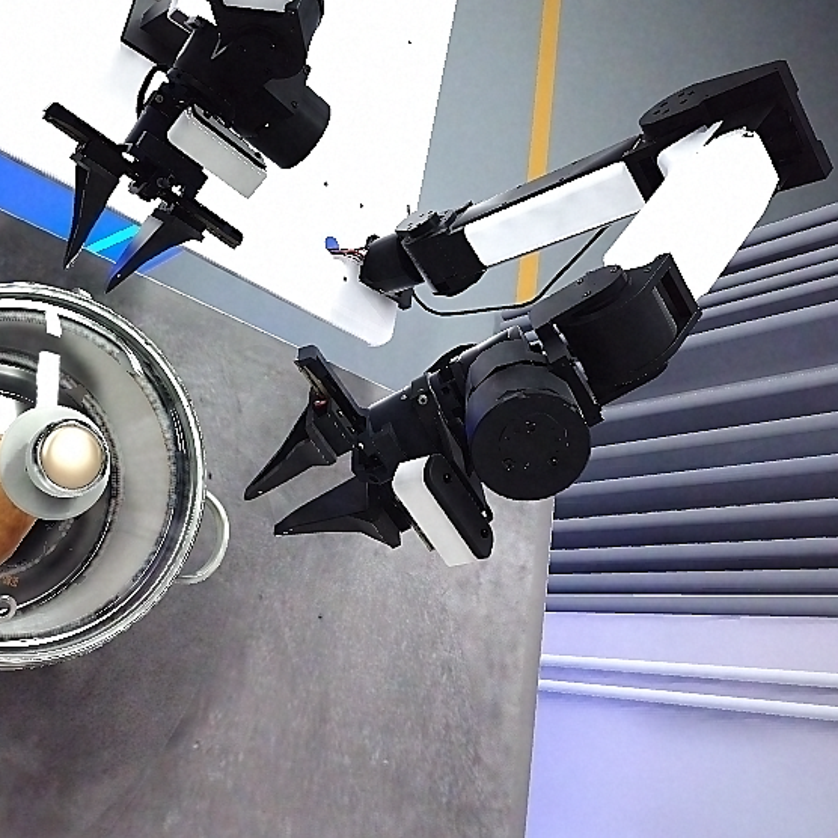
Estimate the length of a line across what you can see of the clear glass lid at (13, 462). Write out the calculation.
Real span ≈ 23.2 cm
Opposite edges: (13, 283), (13, 664)
Apparent span = 664 - 283 = 381 px
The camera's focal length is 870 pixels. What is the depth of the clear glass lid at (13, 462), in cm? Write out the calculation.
Depth = focal length · real span / apparent span = 870 · 23.2 / 381 = 53.0 cm
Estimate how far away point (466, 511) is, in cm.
47.5
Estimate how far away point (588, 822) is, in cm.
162.9
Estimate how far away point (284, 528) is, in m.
0.572
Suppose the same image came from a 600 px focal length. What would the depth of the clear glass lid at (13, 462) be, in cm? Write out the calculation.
Depth = focal length · real span / apparent span = 600 · 23.2 / 381 = 36.5 cm
